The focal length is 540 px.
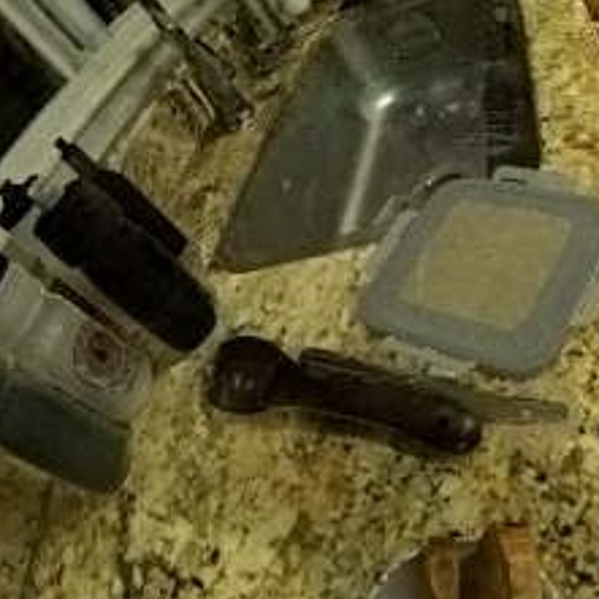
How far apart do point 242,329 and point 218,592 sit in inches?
9.75

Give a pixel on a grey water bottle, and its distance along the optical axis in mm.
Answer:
(25, 416), 404 mm

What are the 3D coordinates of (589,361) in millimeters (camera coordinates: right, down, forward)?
(187, 33, 311)

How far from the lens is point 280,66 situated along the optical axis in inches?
37.56

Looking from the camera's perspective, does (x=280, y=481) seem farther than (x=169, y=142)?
No

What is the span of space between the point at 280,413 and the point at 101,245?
20.9 centimetres

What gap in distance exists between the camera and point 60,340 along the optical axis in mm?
449

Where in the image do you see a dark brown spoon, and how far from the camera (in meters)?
[234,375], 0.467 meters

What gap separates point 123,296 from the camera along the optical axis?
0.474 m

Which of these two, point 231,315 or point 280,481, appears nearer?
point 280,481

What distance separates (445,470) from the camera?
0.319 m

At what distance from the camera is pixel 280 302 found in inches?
20.09

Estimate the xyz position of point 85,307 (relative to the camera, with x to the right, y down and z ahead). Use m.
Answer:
(-0.275, 0.000, 0.658)

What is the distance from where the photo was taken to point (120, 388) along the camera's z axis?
19.59 inches

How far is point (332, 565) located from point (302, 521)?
0.138ft

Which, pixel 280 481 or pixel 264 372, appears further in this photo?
pixel 264 372

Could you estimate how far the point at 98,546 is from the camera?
1.480 ft

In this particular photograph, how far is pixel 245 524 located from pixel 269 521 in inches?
0.90

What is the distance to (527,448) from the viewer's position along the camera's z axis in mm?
298
